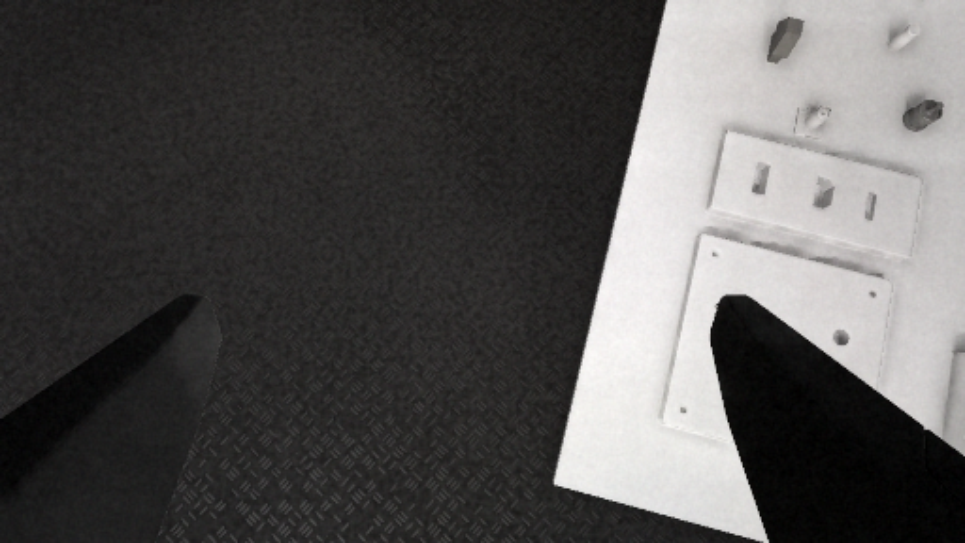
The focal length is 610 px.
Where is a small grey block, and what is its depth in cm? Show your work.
Position in the image: (779, 42)
Edge pixels: (773, 61), (794, 19)
Span in pixels = sqrt((794 - 773)^2 + (61 - 19)^2) = 47 px
True span: about 2.7 cm
Depth = focal length * true span / span in pixels = 610 * 2.7 / 47 = 35.0 cm
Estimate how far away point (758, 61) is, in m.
0.380
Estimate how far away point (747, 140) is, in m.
0.362
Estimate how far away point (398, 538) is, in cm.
34.0
